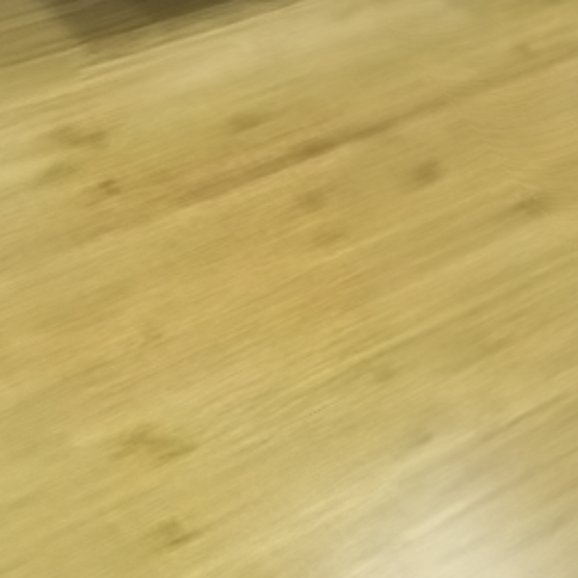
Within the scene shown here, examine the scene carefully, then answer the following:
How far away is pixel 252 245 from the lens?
0.410 meters

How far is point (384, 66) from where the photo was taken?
0.492 meters

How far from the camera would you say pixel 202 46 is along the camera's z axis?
1.584 feet

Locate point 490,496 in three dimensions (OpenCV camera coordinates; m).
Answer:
(0.056, 0.059, 0.356)

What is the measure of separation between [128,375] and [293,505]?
6.3 cm

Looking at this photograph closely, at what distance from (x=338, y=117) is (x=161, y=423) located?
161 millimetres

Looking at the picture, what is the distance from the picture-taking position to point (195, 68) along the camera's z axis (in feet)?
1.551

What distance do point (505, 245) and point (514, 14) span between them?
0.145 m

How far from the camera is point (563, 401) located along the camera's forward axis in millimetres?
385

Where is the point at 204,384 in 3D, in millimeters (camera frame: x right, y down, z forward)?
(-25, 28, 366)

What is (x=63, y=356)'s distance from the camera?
1.196ft

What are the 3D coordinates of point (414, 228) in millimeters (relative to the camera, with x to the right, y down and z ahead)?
(43, -21, 429)

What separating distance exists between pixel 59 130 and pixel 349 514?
0.180 metres

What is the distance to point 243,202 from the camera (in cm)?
42.4

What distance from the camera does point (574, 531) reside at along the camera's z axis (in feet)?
1.157

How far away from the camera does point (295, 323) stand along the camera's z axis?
389 mm
